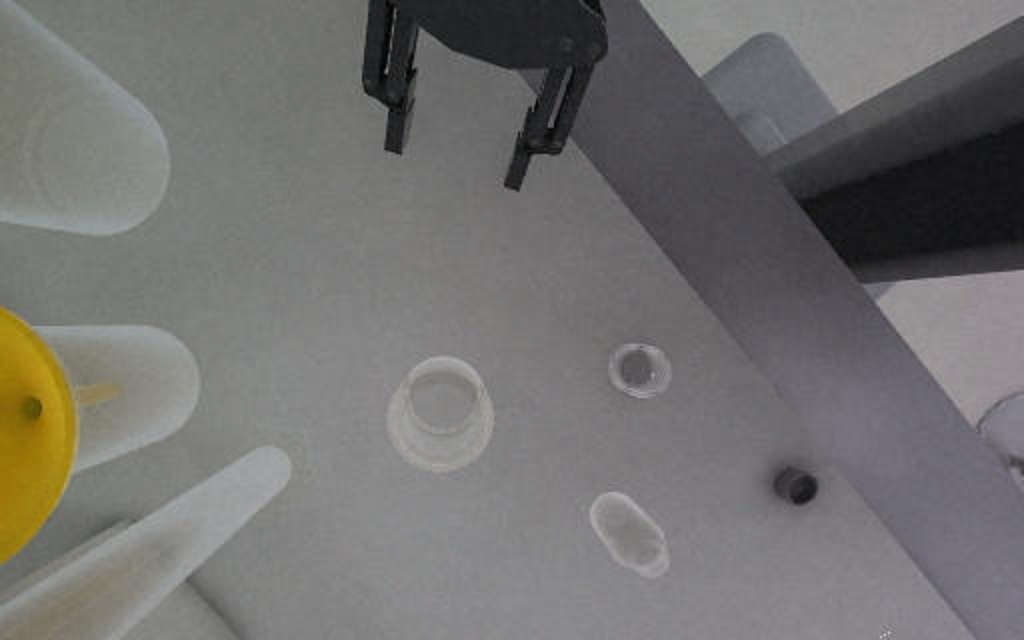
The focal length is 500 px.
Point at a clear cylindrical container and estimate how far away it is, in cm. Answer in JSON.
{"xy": [455, 423], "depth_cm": 25.4}
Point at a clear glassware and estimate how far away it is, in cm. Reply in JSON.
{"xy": [633, 361], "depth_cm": 31.4}
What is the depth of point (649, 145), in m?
0.355
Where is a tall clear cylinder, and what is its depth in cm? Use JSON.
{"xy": [107, 571], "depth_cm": 16.7}
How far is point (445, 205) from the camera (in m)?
0.337
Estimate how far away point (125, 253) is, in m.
0.318
